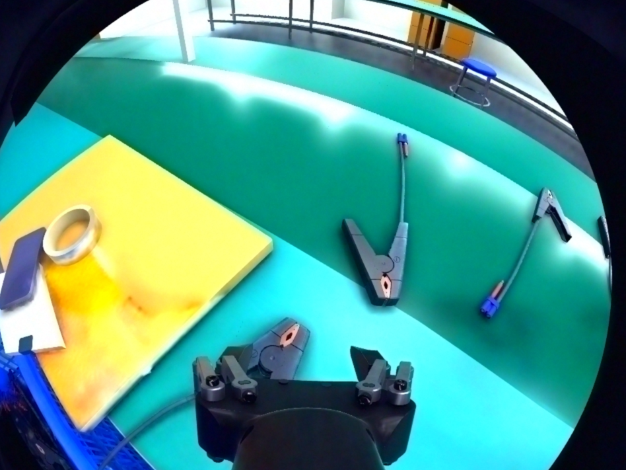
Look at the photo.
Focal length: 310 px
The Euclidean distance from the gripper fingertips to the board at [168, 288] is one hundred seventy-five millimetres.
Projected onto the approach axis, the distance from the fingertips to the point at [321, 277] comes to one hundred twenty-nine millimetres.
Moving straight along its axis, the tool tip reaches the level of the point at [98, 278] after ninety-five millimetres.
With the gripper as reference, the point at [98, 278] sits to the left.
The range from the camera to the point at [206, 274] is three hundred thirty-two millimetres.
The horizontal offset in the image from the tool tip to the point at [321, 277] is twenty-five millimetres right.
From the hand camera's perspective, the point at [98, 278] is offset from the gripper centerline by forty-three millimetres up.
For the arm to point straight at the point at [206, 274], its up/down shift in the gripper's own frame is forty-nine millimetres up.
